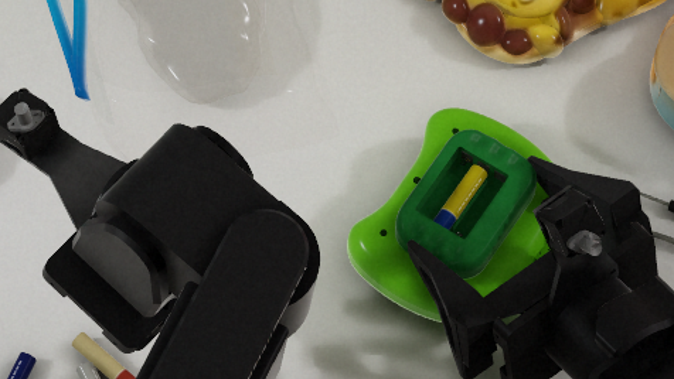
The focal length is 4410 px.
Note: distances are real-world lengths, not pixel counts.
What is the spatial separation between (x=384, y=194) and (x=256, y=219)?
13.36 inches

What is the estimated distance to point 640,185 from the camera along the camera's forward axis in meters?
2.52

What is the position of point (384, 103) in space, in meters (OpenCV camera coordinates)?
(0.027, -0.049, 2.539)

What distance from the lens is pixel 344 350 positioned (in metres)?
2.48

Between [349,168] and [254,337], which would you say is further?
[349,168]

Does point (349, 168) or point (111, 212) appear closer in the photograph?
point (111, 212)

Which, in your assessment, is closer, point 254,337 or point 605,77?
point 254,337

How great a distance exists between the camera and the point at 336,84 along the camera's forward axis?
2.54 m

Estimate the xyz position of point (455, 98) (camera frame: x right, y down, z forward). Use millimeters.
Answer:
(68, -53, 2542)

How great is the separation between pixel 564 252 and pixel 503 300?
0.222 feet

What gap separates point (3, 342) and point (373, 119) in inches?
9.89

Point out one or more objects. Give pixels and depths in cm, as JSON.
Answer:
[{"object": "beige battery", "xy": [106, 368], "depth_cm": 245.6}]

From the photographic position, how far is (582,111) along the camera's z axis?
254.1 cm

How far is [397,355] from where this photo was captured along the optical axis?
247.5 centimetres

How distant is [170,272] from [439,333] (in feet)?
1.00

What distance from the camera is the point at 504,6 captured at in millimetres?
2546

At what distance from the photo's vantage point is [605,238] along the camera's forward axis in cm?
244.1

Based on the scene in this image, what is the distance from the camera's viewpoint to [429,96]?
8.340 ft
